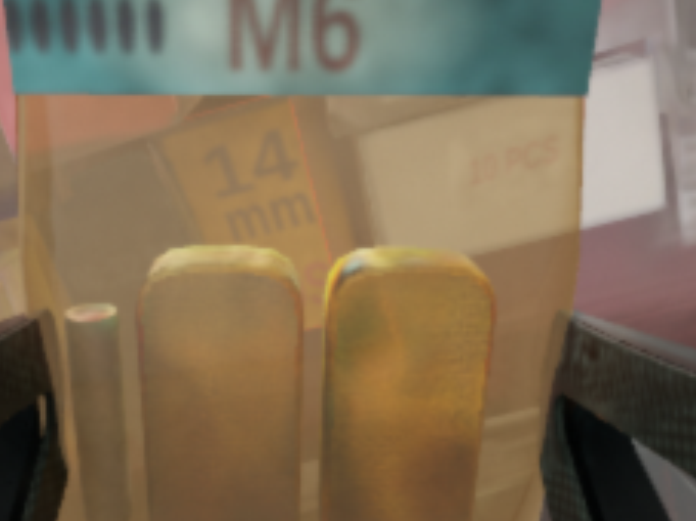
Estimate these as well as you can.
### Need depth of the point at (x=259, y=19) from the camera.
about 8.8 centimeters

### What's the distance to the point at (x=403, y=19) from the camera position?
about 9.0 centimeters

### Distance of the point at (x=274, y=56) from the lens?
about 8.9 centimeters

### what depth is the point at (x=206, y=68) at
about 8.9 centimeters

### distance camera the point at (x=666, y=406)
about 7.1 centimeters

